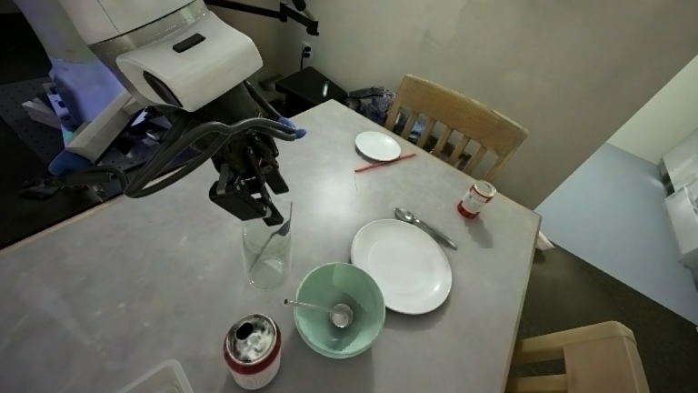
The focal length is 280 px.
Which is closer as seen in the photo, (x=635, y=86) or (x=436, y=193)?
(x=436, y=193)

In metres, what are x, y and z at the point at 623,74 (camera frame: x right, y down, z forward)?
(1.174, -0.522, 1.179)

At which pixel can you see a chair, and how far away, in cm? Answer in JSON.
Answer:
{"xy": [501, 127], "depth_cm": 82.7}

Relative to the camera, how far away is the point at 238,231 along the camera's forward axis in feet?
1.774

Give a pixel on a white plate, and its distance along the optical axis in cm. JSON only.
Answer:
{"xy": [386, 246], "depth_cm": 58.0}

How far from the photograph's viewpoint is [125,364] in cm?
37.0

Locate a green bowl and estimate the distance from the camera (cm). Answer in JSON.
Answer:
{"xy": [327, 287], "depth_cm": 47.8}

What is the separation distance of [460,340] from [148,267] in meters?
0.546

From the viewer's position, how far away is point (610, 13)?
1.114m

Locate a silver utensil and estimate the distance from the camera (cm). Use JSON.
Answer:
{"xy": [337, 318], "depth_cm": 45.9}

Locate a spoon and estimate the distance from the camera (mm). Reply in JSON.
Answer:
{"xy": [402, 212], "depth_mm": 658}

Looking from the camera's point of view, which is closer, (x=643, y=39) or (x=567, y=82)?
(x=643, y=39)

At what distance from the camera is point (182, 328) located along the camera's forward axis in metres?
0.411

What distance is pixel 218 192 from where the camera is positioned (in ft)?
0.823

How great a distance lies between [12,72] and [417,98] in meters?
1.162

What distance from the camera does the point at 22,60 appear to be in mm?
800

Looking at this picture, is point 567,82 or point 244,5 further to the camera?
point 567,82

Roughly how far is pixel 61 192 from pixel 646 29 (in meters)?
1.925

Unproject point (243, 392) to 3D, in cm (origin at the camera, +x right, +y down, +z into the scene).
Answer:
(-14.4, 26.6, 37.4)

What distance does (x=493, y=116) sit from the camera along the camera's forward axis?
0.834 m

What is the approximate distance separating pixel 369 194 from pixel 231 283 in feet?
1.191

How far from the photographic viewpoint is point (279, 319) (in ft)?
1.463
